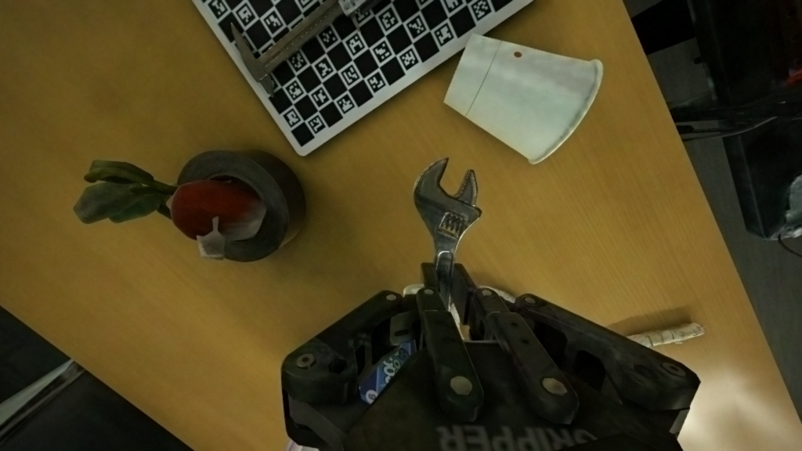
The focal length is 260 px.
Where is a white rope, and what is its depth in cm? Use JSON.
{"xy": [679, 337], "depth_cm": 33.6}
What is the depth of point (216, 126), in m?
0.30
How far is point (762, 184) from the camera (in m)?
0.32
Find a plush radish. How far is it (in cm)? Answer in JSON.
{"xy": [210, 218], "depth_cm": 23.4}
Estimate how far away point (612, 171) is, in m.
0.29
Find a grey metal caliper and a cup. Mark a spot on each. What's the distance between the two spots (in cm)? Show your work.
Grey metal caliper: pixel (264, 66), depth ≈ 26.7 cm
Cup: pixel (496, 95), depth ≈ 21.5 cm
Gap in the image plane ≈ 23.0 cm
Depth gap = 26.7 - 21.5 = 5.2 cm
Straight-line distance = sqrt(gap in the image plane^2 + depth gap^2) = sqrt(23.0^2 + 5.2^2) = 23.6 cm
